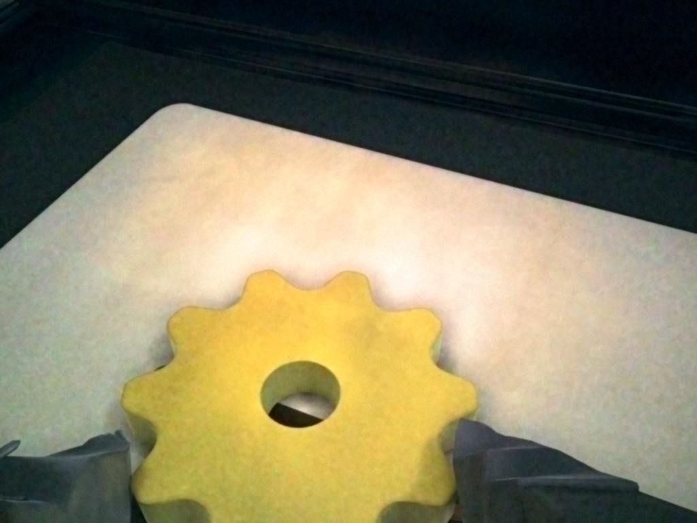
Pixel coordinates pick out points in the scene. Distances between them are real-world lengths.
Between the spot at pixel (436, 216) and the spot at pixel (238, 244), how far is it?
41 mm
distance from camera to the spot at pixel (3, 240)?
310 mm
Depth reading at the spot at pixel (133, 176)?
157 mm
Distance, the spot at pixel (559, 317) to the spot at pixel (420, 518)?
49 mm
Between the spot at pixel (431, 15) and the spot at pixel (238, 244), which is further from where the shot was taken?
the spot at pixel (431, 15)
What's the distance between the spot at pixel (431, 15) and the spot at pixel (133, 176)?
259 mm
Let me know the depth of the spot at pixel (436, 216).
147 mm
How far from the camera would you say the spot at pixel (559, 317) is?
128 mm
